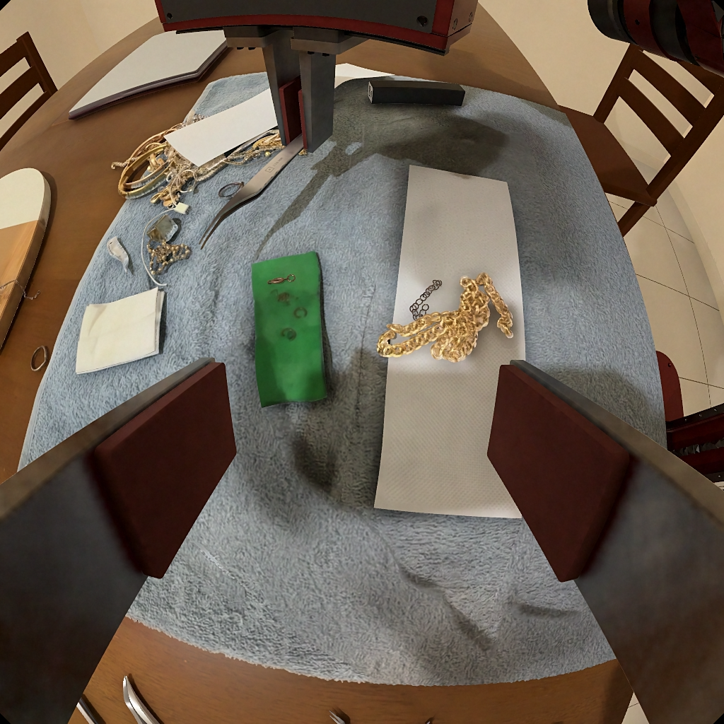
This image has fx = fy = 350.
gripper-frame vertical shift to the curved steel tweezers at (252,194) ... up by 72 mm
the black rectangular block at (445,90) offset from fingertips ... right by 76 mm, up by 208 mm, forward by 237 mm
finger alignment to the folded white wipe at (110,336) ... left by 148 mm, up by 1 mm
required lateral move for the white paper strip at (247,125) ... left
the thick gold chain at (467,314) left/right of gripper ... right
Own-frame vertical end effector shift toward the white paper strip at (247,125) ... up
tip-to-spot at (237,645) offset ... left by 58 mm, down by 127 mm, forward by 7 mm
fingertips to the spot at (41,242) ... left by 293 mm, up by 81 mm, forward by 158 mm
